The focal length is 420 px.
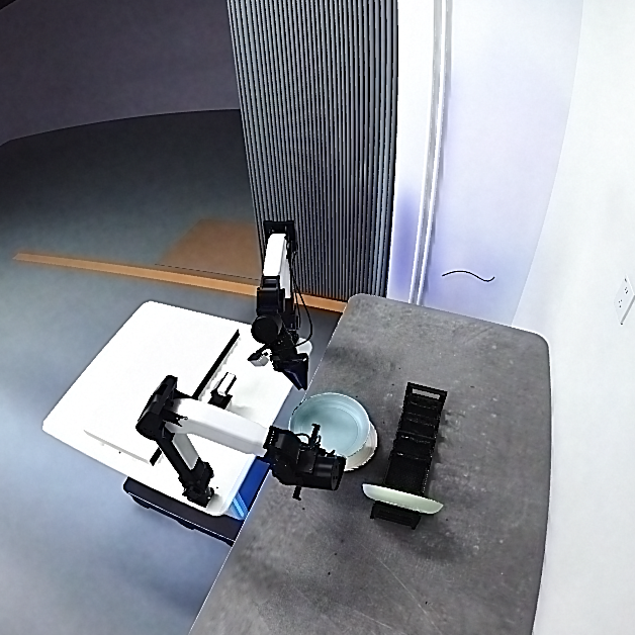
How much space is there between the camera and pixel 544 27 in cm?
125.1

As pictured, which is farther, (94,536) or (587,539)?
(94,536)

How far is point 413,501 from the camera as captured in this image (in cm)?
81.2

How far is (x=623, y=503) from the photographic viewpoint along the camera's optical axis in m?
0.587

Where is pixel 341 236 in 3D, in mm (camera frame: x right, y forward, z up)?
(138, 2407, 468)

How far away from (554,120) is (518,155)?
0.238 metres

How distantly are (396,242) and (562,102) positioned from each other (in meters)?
1.103

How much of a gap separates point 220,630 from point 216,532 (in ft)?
2.554

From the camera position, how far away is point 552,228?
162.0 centimetres

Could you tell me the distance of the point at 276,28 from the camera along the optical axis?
1.709m

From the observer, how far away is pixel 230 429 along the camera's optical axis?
2.278 ft

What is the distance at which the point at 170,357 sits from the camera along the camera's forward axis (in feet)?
4.373

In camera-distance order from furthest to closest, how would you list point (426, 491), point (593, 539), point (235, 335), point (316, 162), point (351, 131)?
point (316, 162) → point (351, 131) → point (235, 335) → point (426, 491) → point (593, 539)

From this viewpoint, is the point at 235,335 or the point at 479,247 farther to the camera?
the point at 479,247

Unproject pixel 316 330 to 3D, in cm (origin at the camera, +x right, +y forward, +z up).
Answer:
(-0.3, 256.5, -7.6)

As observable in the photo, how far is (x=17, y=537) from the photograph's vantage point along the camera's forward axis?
1.524 meters

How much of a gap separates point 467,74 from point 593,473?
154.3 centimetres
